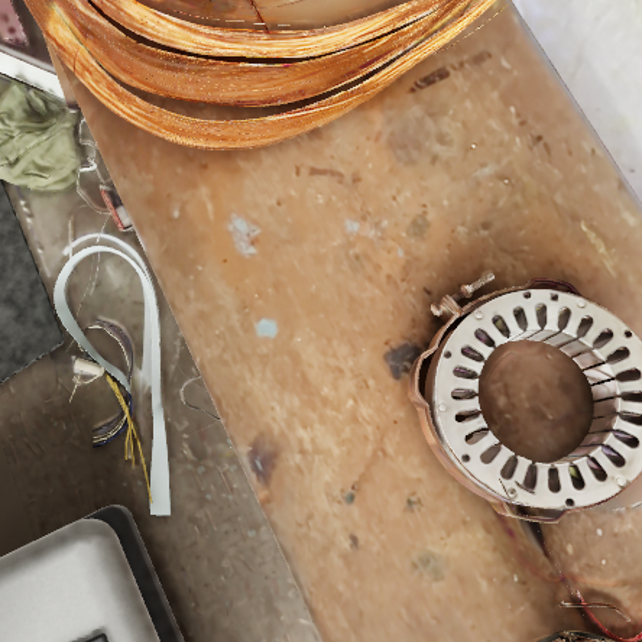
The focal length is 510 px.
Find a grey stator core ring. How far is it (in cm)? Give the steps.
Location: (605, 459)
Endpoints: (474, 282), (597, 504)
Size in pixels = sqrt((597 - 474)**2 + (504 - 282)**2) = 254 px
Actual size ~ 15.7 cm
Distance = focal length * actual size / size in pixels = 510 * 15.7 / 254 = 31.5 cm
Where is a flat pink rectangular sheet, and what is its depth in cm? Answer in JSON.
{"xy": [2, 20], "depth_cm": 97.8}
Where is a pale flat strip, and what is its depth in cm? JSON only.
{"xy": [161, 466], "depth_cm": 82.1}
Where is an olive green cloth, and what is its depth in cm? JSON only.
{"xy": [38, 151], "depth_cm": 89.1}
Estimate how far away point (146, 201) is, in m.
0.373
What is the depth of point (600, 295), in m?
0.355
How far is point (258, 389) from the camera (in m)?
0.345
